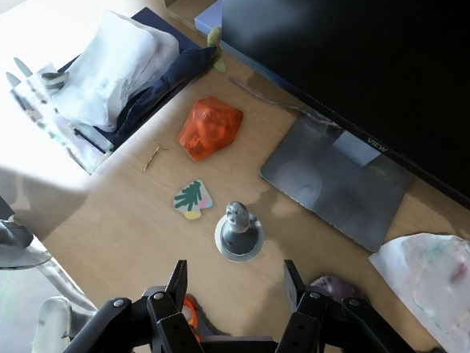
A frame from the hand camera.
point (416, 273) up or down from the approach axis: Down.
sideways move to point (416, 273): Right by 0.310 m.
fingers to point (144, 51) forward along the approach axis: 0.263 m.
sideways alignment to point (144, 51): Left by 0.158 m.
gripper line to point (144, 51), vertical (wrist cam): Up by 0.257 m.
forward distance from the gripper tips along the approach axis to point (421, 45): 0.035 m.
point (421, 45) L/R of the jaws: Right.
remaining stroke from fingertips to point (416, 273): 0.208 m.
